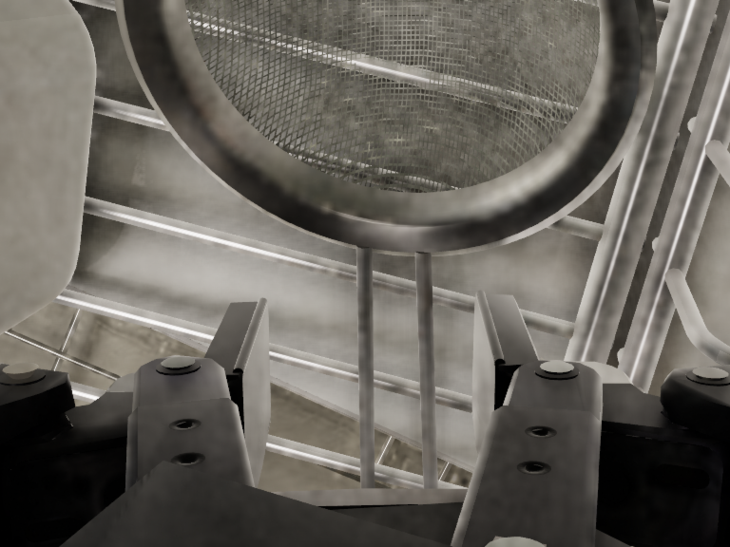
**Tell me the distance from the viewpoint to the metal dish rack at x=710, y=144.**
approximately 18.8 centimetres

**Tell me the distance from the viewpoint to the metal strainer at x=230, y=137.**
approximately 18.6 centimetres

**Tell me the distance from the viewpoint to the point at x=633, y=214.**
approximately 19.7 centimetres

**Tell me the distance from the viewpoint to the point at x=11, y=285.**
approximately 19.4 centimetres

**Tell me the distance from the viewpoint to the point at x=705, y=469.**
approximately 13.9 centimetres

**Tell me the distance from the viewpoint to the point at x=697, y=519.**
approximately 14.1 centimetres

